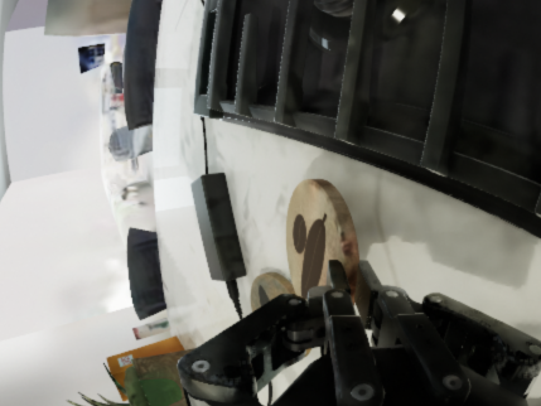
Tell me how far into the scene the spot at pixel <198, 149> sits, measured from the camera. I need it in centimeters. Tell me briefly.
Somewhere near 43.1 centimeters.
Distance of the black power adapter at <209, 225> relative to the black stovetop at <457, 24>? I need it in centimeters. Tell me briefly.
30.5 centimeters
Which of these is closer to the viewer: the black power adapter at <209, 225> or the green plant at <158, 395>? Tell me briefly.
The black power adapter.
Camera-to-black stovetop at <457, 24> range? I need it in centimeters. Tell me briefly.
Approximately 10.2 centimeters.
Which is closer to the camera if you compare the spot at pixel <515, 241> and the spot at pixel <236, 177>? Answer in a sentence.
That would be the spot at pixel <515, 241>.
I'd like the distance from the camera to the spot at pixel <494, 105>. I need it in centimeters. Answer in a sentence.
The spot at pixel <494, 105> sits about 13.6 centimeters away.
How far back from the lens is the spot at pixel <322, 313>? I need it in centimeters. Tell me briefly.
11.6 centimeters from the camera.
